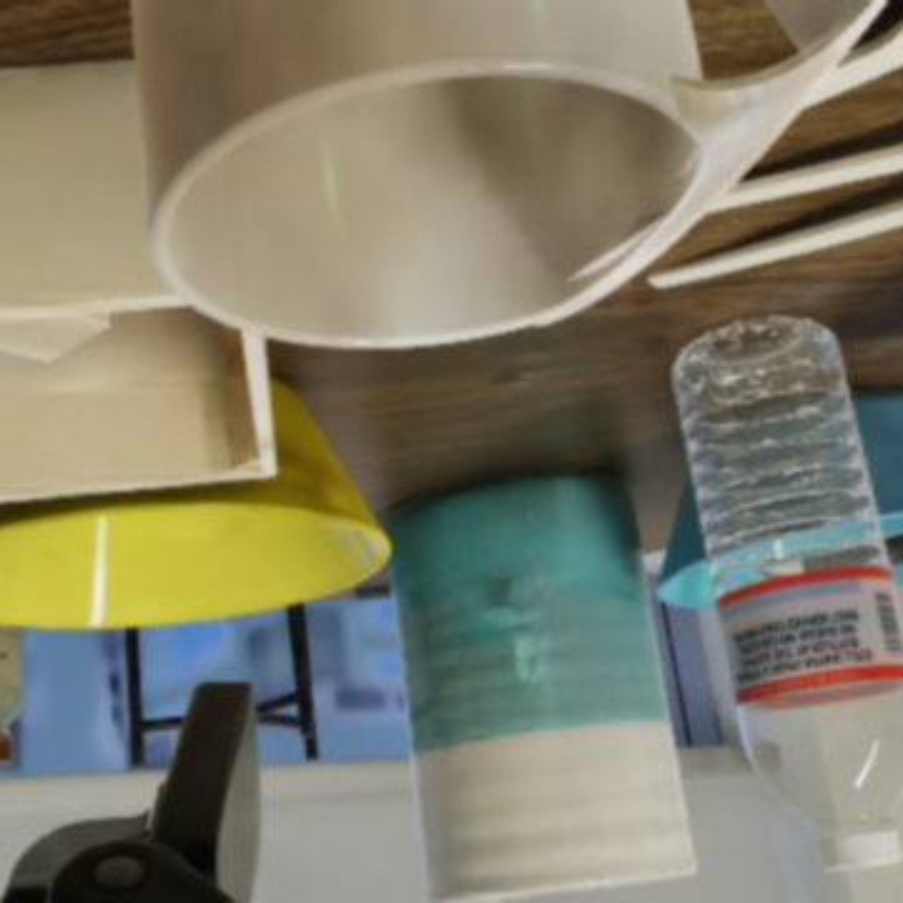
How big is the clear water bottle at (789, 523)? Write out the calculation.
Physical size ≈ 18.1 cm
Edges: (746, 321), (856, 830)
Apparent size = sqrt((856 - 746)^2 + (830 - 321)^2) = 521 px
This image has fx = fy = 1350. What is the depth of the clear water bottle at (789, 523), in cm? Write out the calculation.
Distance from the camera = focal length * physical size / apparent size = 1350 * 18.1 / 521 = 46.9 cm
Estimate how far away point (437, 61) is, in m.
0.149
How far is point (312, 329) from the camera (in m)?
0.216
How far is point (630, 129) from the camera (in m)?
0.207
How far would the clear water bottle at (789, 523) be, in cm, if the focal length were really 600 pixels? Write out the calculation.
Distance from the camera = focal length * physical size / apparent size = 600 * 18.1 / 521 = 20.8 cm
